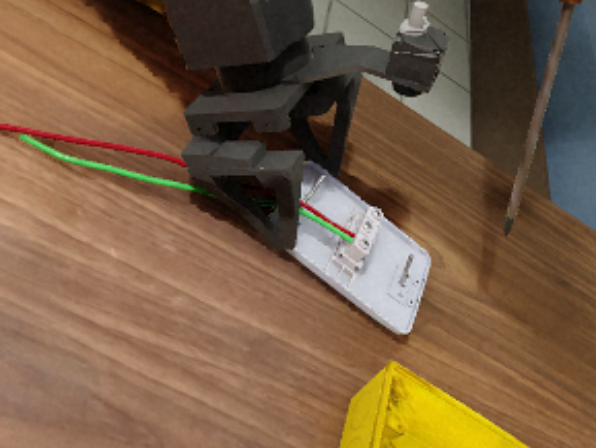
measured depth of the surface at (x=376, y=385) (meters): 0.340
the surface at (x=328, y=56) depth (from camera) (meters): 0.339
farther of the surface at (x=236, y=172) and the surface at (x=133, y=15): surface at (x=133, y=15)
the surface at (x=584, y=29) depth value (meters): 2.044
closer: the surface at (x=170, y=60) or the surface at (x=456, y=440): surface at (x=456, y=440)
